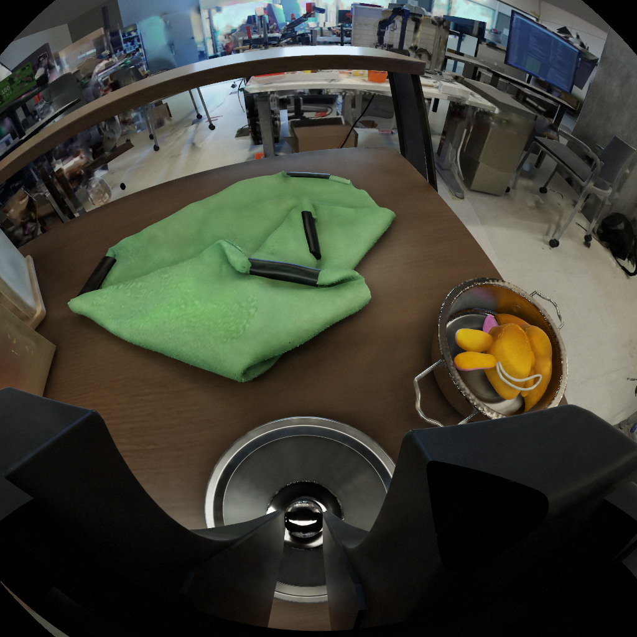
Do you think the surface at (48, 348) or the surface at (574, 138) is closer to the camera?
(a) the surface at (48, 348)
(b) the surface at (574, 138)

a

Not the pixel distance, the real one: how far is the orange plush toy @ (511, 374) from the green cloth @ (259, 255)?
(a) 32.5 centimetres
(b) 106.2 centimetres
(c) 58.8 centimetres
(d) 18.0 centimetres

d

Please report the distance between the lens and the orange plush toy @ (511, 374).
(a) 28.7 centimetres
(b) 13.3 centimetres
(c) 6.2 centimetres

b

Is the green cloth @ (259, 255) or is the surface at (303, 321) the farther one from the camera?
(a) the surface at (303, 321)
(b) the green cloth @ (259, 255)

b

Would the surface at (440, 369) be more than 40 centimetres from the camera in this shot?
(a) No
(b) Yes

a

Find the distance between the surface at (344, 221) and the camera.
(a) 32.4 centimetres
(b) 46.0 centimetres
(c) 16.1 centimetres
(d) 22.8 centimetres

d

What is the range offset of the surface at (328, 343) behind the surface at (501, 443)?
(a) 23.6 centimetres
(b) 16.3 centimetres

b

